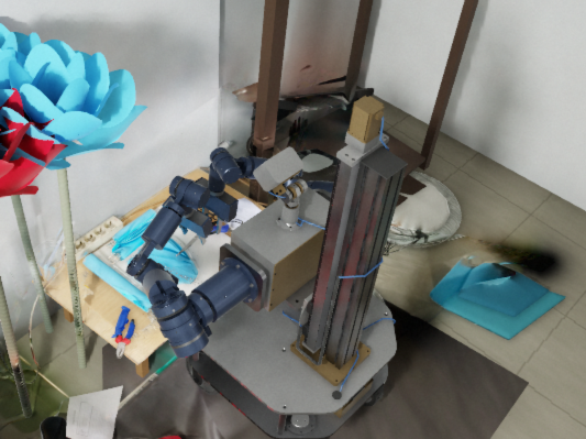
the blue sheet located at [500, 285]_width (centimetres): 28
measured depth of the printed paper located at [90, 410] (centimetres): 256
